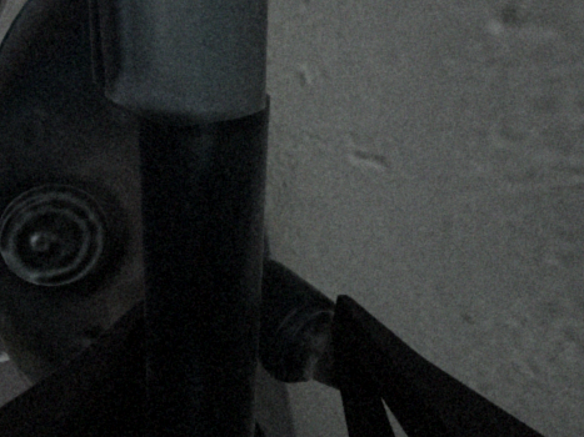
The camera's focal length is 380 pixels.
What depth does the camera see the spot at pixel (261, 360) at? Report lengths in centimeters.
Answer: 12.4 cm from the camera.
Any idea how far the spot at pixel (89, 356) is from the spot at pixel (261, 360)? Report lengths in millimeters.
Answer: About 62 mm, straight-line.
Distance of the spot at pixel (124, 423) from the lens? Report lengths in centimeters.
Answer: Estimated at 8.9 cm.
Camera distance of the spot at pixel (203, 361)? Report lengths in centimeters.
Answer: It's roughly 8.1 cm from the lens.
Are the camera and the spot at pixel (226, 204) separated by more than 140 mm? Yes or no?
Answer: no
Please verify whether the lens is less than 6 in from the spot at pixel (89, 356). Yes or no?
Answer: yes
